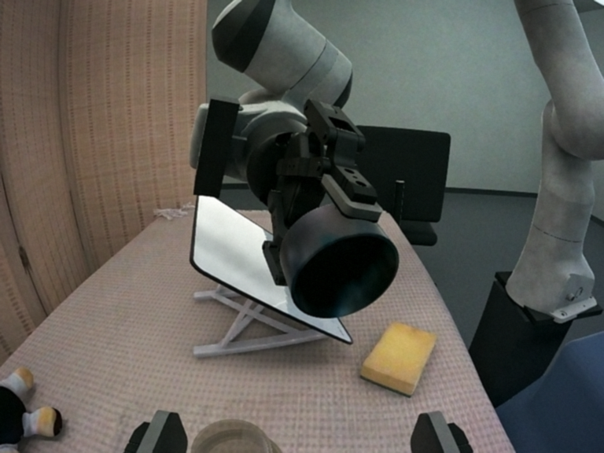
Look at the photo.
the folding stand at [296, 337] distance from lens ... 41.4 cm.
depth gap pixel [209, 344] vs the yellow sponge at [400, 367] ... 6.2 cm.
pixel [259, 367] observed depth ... 37.3 cm.
